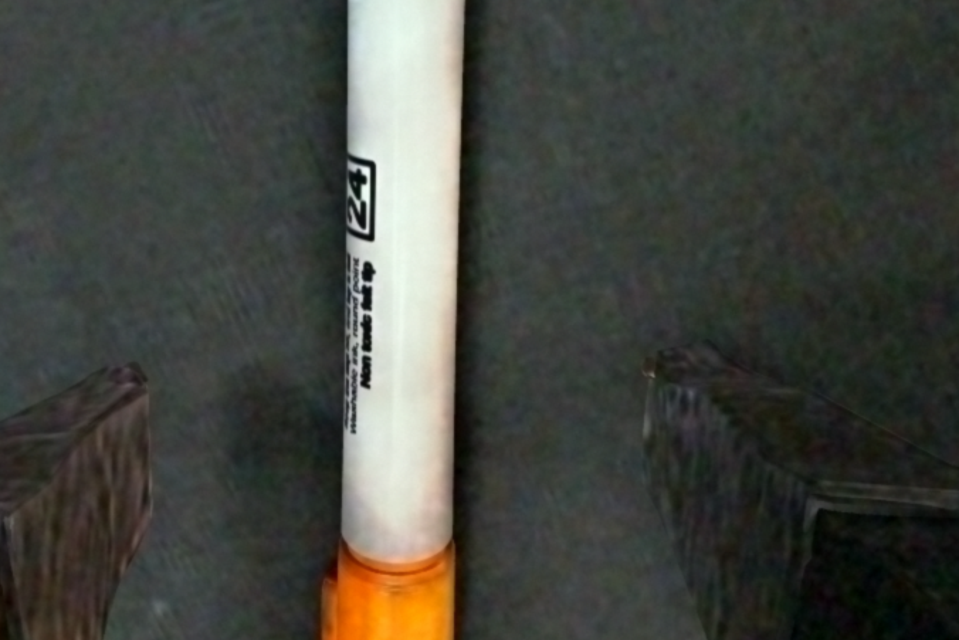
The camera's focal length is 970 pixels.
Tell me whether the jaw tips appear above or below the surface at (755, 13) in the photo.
below

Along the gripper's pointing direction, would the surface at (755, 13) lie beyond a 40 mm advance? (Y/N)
N

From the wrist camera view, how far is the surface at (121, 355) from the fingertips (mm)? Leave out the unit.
38

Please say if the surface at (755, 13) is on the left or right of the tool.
right

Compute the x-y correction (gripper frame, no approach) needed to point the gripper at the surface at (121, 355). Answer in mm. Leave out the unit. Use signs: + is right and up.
-32, -11

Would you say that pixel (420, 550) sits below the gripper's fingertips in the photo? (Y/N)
Y

